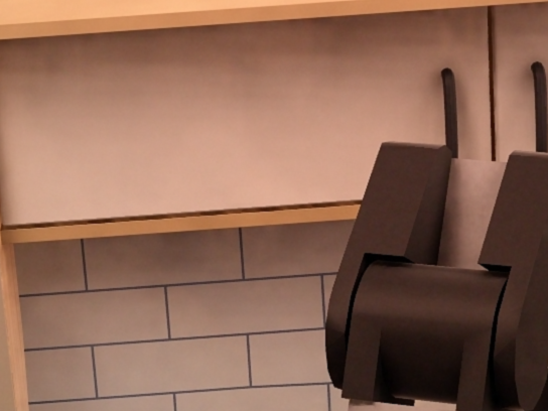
Operator: Pixel (413, 172) to pixel (508, 52), how far?
1) 15 cm
2) 30 cm
Robot: 2)
Operator: Work out how far pixel (315, 129) is from the camera's viewpoint.
1) 71 cm
2) 281 cm
3) 36 cm
4) 142 cm
Robot: 4)
Operator: Please estimate how far pixel (325, 300) lies from pixel (378, 257).
1) 12 cm
2) 42 cm
3) 23 cm
Robot: 2)
Operator: closest to cam between pixel (413, 172) and pixel (304, 236)?
1) pixel (413, 172)
2) pixel (304, 236)
Robot: 1)
Operator: In this picture, how far from the camera is pixel (325, 300)?
1) 305 cm
2) 152 cm
Robot: 2)
Operator: Tell me the distance from the viewpoint to pixel (508, 52).
1) 83 cm
2) 140 cm
Robot: 2)
Operator: If I drew a straight line from pixel (473, 245) to pixel (315, 129), how long would it be?
1) 30 cm
2) 8 cm
3) 4 cm
4) 15 cm
Robot: 1)
Operator: Estimate depth: pixel (378, 257).
1) 30 cm
2) 58 cm
3) 111 cm
Robot: 3)
